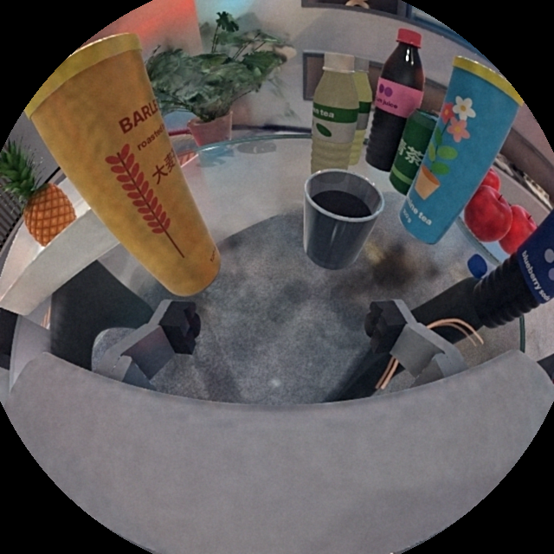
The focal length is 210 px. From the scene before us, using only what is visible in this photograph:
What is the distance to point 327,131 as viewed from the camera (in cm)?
18.2

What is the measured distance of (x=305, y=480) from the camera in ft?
0.080

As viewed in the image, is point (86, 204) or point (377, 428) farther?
point (86, 204)

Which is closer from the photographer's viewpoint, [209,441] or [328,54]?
[209,441]

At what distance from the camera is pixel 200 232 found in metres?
0.148

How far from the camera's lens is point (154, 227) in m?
0.108

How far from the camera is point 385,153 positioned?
0.771 ft

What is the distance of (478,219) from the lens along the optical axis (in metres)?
0.165

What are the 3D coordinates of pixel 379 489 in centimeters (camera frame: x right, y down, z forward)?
(1.9, 3.9, 2.0)

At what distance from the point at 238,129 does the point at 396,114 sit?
4.570ft

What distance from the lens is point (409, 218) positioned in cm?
19.7

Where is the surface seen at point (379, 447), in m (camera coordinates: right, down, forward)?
(0.020, 0.034, 0.028)

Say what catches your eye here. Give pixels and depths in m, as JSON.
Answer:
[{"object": "blue tea caddy", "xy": [454, 170], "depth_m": 0.118}, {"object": "pineapple", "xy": [53, 201], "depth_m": 0.173}, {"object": "potted plant", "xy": [206, 81], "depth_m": 0.523}, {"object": "yellow tea caddy", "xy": [112, 123], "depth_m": 0.052}]

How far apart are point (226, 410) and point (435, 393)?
50mm

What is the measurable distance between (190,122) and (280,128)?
57.9 centimetres

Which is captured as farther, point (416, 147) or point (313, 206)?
point (416, 147)

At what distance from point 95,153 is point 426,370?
159mm

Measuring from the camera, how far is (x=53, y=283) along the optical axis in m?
0.183
